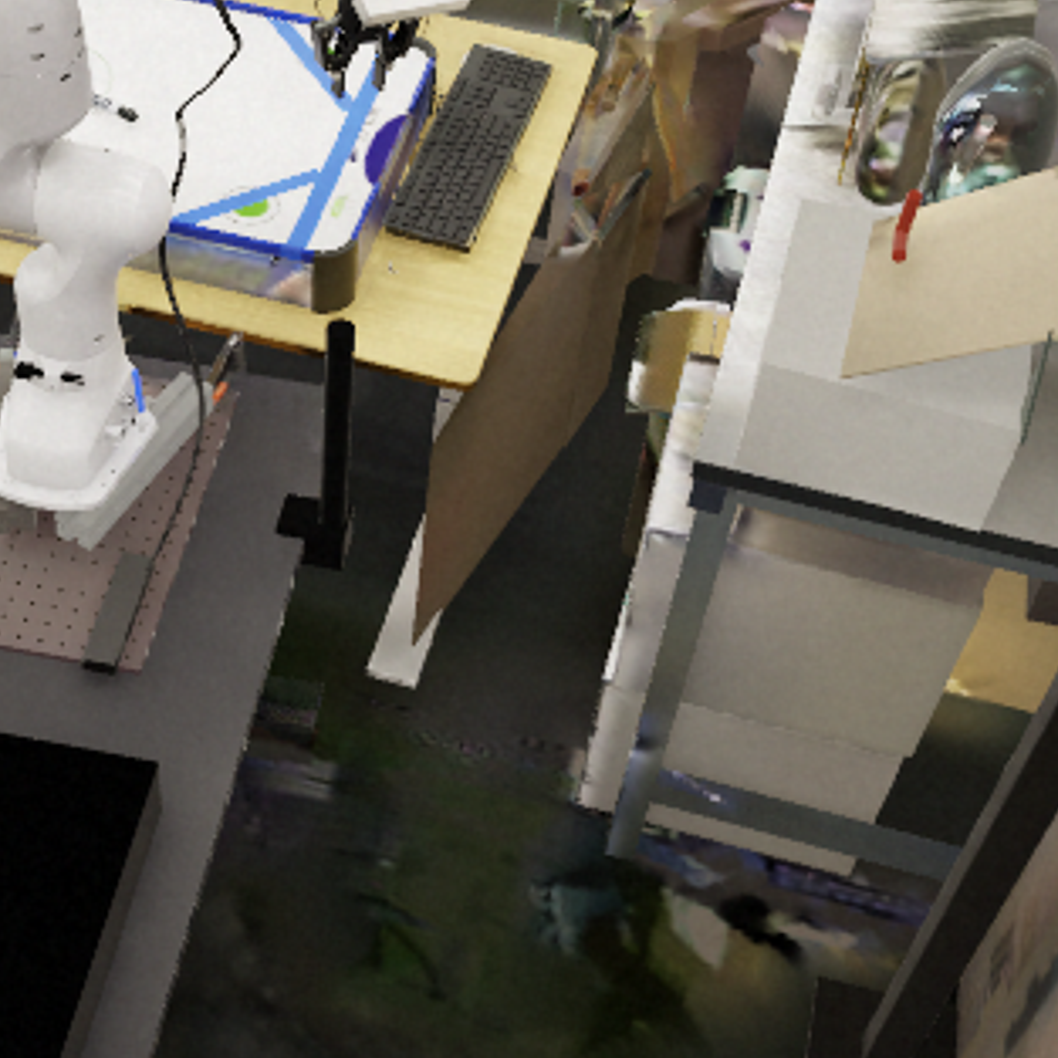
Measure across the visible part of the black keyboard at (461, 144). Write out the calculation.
True size ≈ 14.6 cm
Edge pixels: (429, 129), (516, 171)
Size in the image = √((516 - 429)² + (171 - 129)²) = 97 px
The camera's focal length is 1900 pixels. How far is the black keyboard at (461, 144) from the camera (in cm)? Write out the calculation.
Depth = focal length × true size / size in the image = 1900 × 14.6 / 97 = 286.0 cm
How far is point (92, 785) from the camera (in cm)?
190.3
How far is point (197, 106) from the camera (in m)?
2.65
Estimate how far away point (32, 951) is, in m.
1.78
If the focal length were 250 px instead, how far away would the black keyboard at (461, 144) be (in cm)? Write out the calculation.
Depth = focal length × true size / size in the image = 250 × 14.6 / 97 = 37.6 cm
